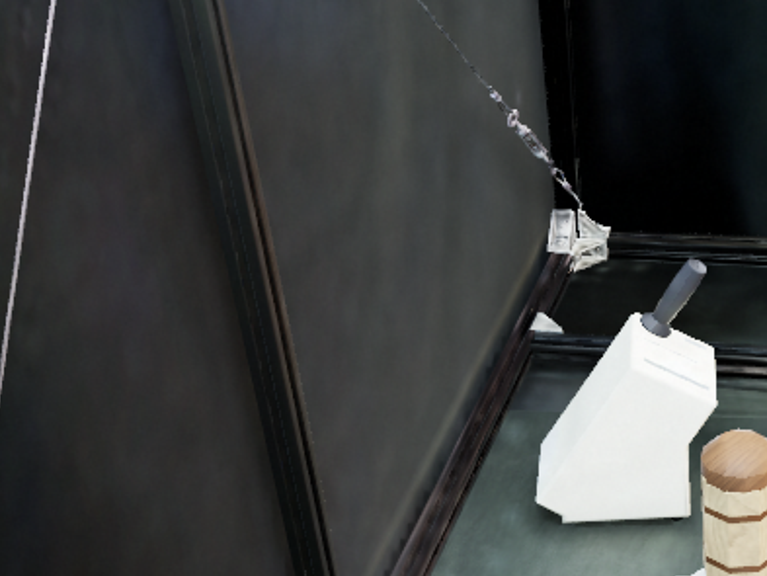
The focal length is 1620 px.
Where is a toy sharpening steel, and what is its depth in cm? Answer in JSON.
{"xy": [658, 323], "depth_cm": 111.5}
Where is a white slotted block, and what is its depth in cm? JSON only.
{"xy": [629, 411], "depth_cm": 110.0}
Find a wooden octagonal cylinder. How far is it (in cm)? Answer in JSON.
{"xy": [738, 553], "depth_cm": 94.9}
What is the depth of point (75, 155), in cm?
71.1
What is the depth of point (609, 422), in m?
1.108
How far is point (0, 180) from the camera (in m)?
0.660
